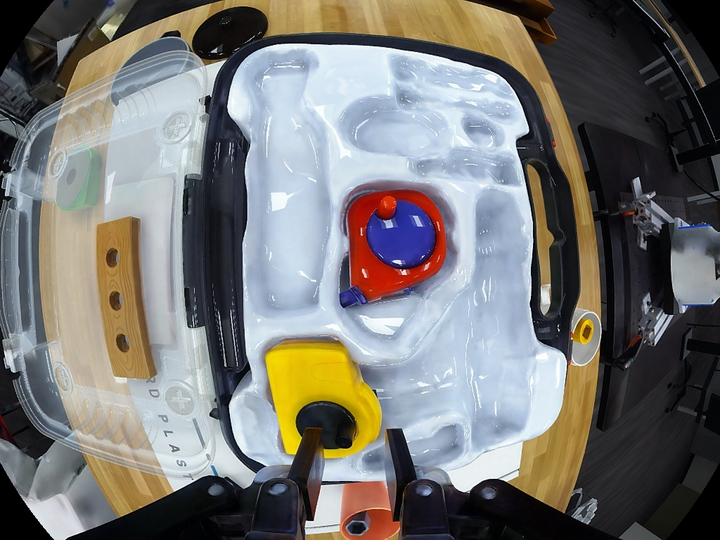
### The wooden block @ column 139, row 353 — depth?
6 inches

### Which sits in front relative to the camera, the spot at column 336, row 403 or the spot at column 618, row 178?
the spot at column 336, row 403

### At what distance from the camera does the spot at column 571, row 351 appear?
6 inches

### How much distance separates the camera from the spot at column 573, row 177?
13 inches

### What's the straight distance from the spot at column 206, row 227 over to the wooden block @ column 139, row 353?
4 inches

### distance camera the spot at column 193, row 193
5 inches

